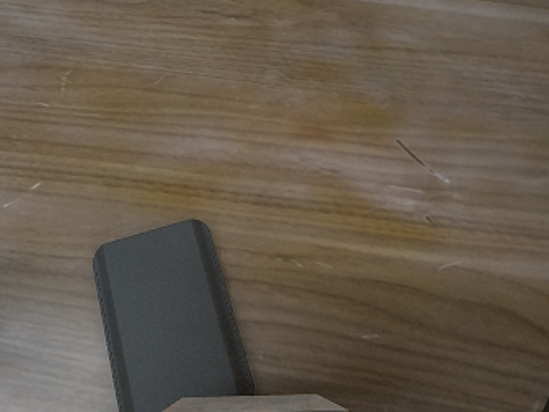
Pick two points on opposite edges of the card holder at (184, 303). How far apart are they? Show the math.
Real size ≈ 6.4 cm
Edges: (104, 328), (231, 305)
Size in pixels = √((231 - 104)² + (328 - 305)²) = 129 px
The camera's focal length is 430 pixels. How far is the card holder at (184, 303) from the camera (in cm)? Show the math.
Depth = focal length · real size / size in pixels = 430 · 6.4 / 129 = 21.3 cm
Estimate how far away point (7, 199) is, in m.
0.244
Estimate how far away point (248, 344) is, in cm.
21.9
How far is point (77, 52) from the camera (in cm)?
28.1
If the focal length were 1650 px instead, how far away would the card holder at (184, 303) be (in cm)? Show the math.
Depth = focal length · real size / size in pixels = 1650 · 6.4 / 129 = 81.9 cm
